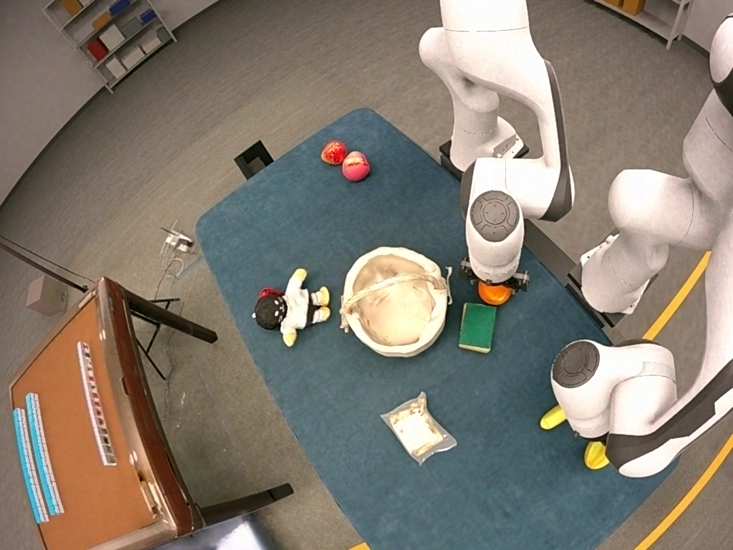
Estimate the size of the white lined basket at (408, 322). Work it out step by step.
Real size ~ 22.0 cm
Opposite edges: (378, 352), (412, 250)
Size in pixels = sqrt((412 - 378)**2 + (352 - 250)**2) = 108 px
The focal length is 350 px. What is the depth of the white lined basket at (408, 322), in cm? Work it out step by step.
Distance from the camera = focal length * real size / size in pixels = 350 * 22.0 / 108 = 71.3 cm
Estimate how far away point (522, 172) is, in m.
0.477
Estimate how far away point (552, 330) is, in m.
0.717
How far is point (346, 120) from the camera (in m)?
1.102
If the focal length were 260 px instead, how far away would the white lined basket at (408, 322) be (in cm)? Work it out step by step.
Distance from the camera = focal length * real size / size in pixels = 260 * 22.0 / 108 = 53.0 cm
